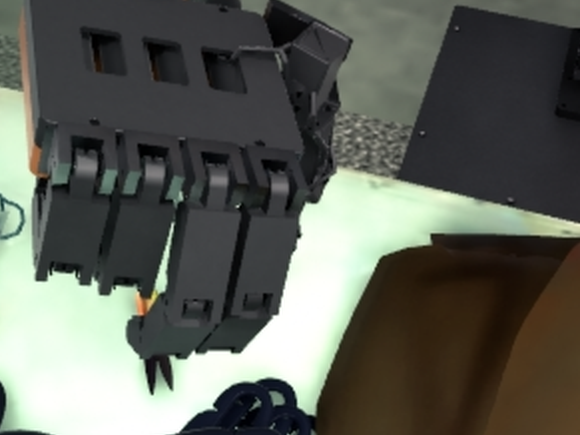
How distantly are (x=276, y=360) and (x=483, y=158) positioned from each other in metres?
0.710

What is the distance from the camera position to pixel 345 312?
85.0 cm

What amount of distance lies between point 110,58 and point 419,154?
931mm

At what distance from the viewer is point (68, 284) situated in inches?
34.38

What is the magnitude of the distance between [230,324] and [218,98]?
11.2 centimetres

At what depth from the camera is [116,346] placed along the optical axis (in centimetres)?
83.2

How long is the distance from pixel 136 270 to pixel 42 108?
0.276 feet

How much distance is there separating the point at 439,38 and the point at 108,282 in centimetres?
182.3

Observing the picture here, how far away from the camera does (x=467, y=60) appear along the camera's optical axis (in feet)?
5.206

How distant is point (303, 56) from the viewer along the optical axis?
0.587m

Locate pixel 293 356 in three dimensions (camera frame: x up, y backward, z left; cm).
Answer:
(-10.5, -82.3, -0.3)

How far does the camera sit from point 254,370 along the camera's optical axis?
32.07 inches

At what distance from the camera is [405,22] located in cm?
229.5

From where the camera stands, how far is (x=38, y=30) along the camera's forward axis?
21.36 inches

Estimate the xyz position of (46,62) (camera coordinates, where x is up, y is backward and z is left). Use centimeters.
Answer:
(7.1, -52.7, 11.2)

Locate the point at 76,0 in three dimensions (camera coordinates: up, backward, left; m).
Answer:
(0.108, -0.571, 0.106)

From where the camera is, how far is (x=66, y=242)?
1.655 feet
